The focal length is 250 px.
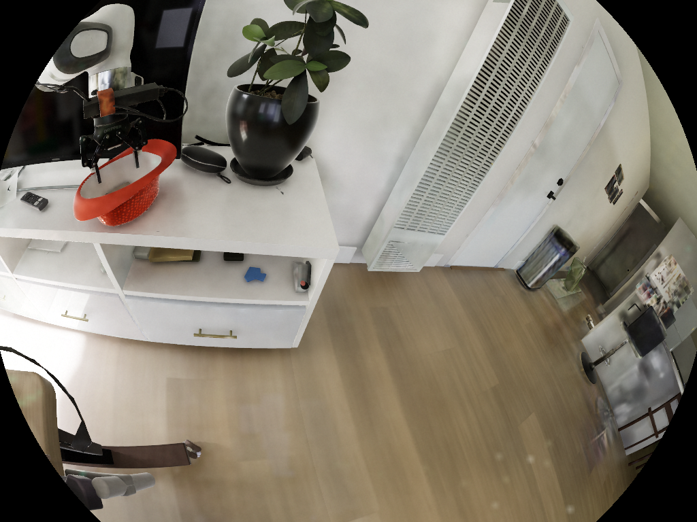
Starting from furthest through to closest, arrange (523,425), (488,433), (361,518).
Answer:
(523,425) > (488,433) > (361,518)

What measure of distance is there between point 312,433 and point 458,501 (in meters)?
0.731

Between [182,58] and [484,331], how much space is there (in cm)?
187.9

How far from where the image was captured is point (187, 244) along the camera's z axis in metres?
0.409

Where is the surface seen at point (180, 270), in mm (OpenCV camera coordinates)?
(-451, 25, 558)

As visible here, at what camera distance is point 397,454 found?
2.468 feet

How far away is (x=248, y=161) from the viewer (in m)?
0.527

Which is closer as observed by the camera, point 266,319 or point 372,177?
point 266,319

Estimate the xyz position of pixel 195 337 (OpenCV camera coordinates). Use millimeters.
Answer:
(-486, 242, 656)

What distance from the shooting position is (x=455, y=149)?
2.735ft

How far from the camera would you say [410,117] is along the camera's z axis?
83.3 cm

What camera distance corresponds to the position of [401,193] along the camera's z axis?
1032mm

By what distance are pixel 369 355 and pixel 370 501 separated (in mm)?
637

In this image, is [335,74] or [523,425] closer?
[335,74]

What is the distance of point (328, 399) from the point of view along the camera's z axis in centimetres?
84.8

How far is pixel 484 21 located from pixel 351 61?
1.807ft

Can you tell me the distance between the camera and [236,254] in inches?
25.40

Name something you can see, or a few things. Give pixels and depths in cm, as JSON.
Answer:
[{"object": "black case", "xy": [205, 164], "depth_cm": 51.7}, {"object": "plant", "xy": [251, 117], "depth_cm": 42.7}, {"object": "red container", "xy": [152, 153], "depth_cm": 39.0}]
